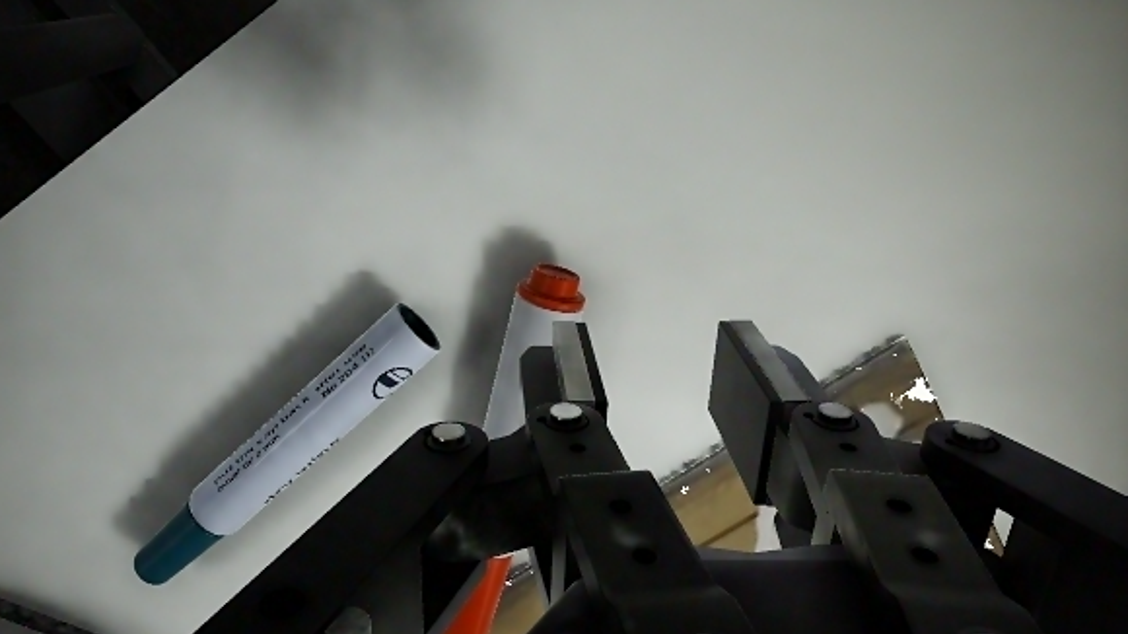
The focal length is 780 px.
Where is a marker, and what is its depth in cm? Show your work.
Location: (308, 436)
Endpoints: (201, 524), (424, 321)
Size in pixels = √((424 - 201)² + (524 - 321)²) = 302 px
Actual size ≈ 9.1 cm
Distance = focal length × actual size / size in pixels = 780 × 9.1 / 302 = 23.5 cm
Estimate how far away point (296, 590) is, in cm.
8.9
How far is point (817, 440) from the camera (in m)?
0.12
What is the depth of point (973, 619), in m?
0.08
